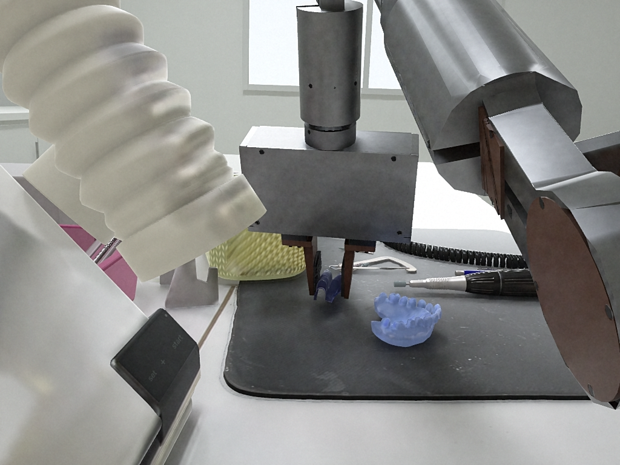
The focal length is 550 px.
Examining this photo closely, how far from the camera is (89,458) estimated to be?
0.221 meters

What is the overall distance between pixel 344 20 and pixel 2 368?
295mm

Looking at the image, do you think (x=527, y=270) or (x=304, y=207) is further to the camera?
(x=527, y=270)

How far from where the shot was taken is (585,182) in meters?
0.153

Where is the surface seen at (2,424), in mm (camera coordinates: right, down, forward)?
(-112, 70, 200)

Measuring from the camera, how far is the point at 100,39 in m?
0.207

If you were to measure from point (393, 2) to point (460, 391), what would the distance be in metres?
0.255

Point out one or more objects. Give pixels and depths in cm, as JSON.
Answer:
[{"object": "blue articulating paper strip", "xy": [327, 282], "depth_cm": 52.3}, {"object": "blue dental cast", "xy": [414, 326], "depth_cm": 44.4}, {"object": "black handpiece cable", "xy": [445, 254], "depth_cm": 68.7}, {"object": "rotary handpiece", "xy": [517, 277], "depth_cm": 55.9}, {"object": "grey stand", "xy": [195, 288], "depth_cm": 52.1}, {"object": "steel caliper", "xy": [383, 258], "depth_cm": 68.6}]

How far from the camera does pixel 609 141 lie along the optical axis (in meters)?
0.181

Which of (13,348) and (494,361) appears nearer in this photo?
(13,348)

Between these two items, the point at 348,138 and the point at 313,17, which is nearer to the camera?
the point at 313,17

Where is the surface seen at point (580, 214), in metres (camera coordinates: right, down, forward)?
(0.069, -0.005, 0.140)

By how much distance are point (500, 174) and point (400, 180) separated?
24.2 centimetres

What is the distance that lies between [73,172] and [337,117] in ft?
0.778

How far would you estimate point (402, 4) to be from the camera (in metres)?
0.264

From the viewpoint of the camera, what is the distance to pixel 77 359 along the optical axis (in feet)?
0.829

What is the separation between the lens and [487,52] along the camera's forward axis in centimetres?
20.7

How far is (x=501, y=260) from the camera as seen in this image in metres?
0.667
